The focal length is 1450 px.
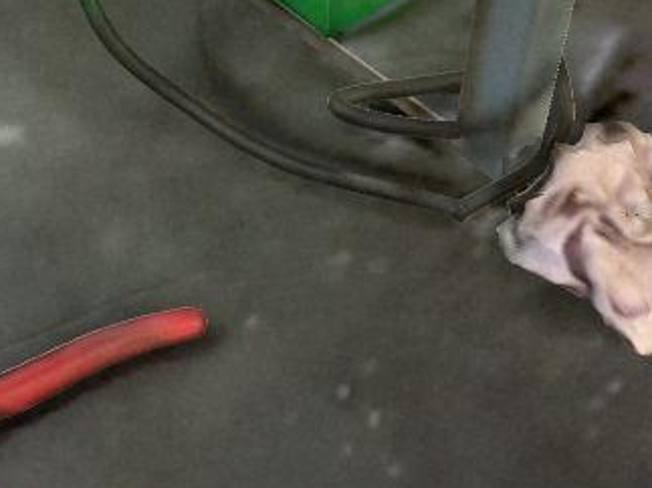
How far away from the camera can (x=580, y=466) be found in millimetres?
551

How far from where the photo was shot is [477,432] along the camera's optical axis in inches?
21.98

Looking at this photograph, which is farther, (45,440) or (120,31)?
(120,31)

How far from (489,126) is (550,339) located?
3.78 inches

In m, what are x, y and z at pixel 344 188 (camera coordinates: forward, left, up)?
(0.609, -0.008, 0.023)

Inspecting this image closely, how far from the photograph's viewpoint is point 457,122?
0.631 m

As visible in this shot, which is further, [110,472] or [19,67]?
[19,67]

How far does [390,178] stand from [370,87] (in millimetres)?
42

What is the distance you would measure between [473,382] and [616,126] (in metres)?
0.139

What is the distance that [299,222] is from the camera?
618 millimetres

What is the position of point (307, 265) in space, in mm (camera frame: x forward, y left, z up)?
(605, 8, -9)

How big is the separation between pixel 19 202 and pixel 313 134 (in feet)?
0.431

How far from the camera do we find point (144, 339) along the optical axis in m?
0.562

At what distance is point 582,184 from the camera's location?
0.601 metres

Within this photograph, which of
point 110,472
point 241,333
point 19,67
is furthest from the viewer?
point 19,67

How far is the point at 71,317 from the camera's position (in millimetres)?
584

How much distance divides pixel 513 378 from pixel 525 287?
1.80 inches

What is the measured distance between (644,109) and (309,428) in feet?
0.761

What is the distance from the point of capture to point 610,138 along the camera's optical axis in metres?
0.625

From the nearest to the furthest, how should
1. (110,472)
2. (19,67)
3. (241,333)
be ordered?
(110,472) → (241,333) → (19,67)

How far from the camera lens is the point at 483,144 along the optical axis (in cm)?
62.6

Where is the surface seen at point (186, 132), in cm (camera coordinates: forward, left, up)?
(64.7, 6.2, 5.0)
